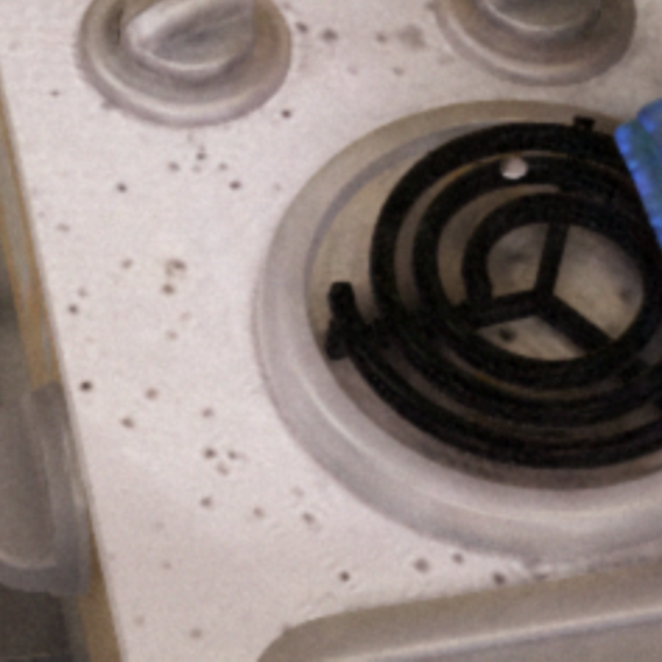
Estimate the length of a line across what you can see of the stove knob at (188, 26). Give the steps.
Physical size ≈ 3.5 cm
Edge pixels: (120, 26), (256, 26)
Size in the image = 256 − 120 = 136 px
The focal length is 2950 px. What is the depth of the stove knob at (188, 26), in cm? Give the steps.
Depth = focal length × physical size / size in the image = 2950 × 3.5 / 136 = 75.9 cm
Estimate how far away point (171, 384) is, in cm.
69.5
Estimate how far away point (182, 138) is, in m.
0.743
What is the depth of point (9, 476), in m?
0.735
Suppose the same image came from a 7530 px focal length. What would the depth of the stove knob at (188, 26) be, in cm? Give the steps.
Depth = focal length × physical size / size in the image = 7530 × 3.5 / 136 = 193.8 cm
